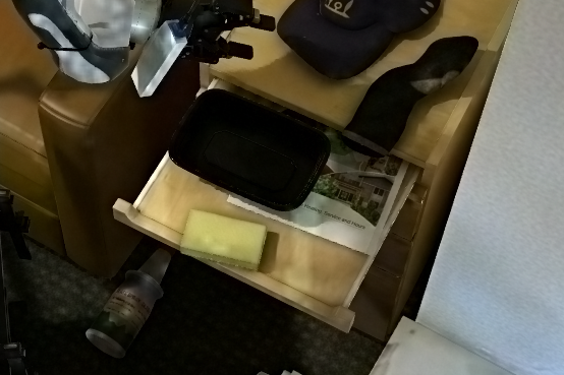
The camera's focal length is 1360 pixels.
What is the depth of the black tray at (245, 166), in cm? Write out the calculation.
Actual size ≈ 22.4 cm
Edge pixels: (182, 118), (317, 179)
Size in pixels = √((317 − 182)² + (179 − 118)²) = 148 px
Distance from the camera = focal length × actual size / size in pixels = 1360 × 22.4 / 148 = 205.8 cm
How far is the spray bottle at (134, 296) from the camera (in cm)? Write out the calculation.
Actual size ≈ 7.9 cm
Edge pixels: (118, 286), (152, 308)
Size in pixels = √((152 − 118)² + (308 − 286)²) = 40 px
Distance from the camera = focal length × actual size / size in pixels = 1360 × 7.9 / 40 = 268.6 cm
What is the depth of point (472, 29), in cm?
210.4
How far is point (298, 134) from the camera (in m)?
2.035
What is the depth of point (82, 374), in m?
2.634
